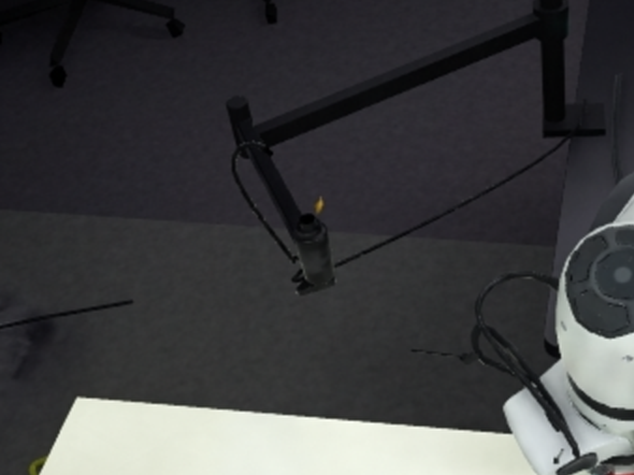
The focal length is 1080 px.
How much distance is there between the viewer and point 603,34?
1.463 meters

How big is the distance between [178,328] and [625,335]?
70.25 inches

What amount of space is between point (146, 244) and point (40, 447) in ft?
1.873

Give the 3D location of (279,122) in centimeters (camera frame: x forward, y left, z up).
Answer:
(117.7, 4.0, 12.6)

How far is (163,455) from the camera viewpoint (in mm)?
1125

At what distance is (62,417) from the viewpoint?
2217 millimetres

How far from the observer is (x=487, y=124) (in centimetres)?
264.2

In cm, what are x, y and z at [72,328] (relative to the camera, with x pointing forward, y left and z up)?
(239.6, 53.5, -19.8)

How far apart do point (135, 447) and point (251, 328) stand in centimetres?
116.0

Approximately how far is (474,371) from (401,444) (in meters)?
1.053

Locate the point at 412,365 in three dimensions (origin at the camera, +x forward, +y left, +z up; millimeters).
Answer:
(2146, -191, -255)

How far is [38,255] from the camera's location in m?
2.591

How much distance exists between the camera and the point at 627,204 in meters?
0.700

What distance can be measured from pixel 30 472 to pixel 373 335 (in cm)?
71.9

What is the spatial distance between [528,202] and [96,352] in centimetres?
100.6

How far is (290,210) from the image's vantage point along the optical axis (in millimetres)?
1030

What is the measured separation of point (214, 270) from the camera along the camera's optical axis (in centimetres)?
244.5

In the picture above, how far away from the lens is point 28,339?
2395 millimetres
